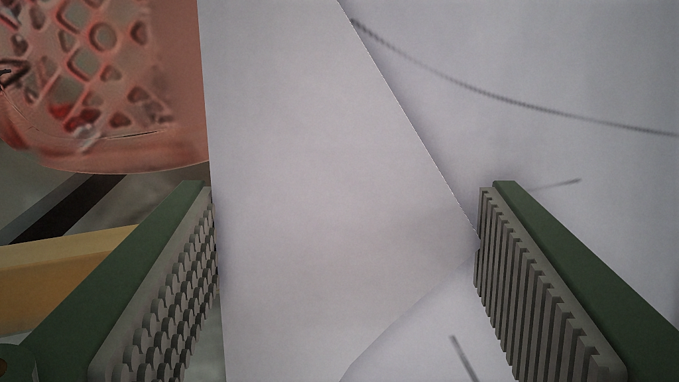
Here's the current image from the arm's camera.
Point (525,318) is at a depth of 10.2 cm.
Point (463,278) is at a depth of 16.4 cm.
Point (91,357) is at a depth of 7.4 cm.
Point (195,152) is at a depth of 55.5 cm.
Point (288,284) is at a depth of 13.8 cm.
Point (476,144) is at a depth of 15.3 cm.
